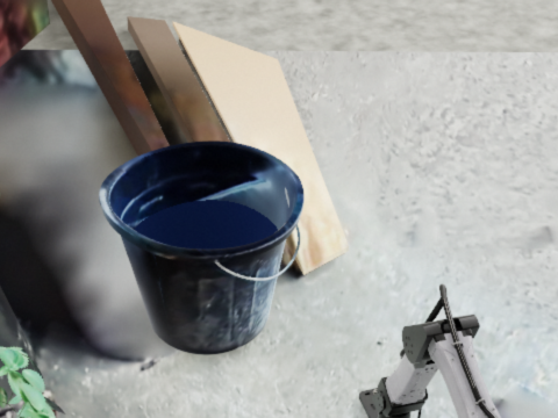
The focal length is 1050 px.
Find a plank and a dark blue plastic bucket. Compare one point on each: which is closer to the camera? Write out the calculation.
Plank: pixel (124, 79), depth: about 299.3 cm
Dark blue plastic bucket: pixel (230, 237), depth: about 237.6 cm
Compare the depths: 237.6 < 299.3
Closer: dark blue plastic bucket
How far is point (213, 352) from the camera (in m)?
2.226
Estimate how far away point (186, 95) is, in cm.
299.2
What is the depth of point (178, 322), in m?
2.171
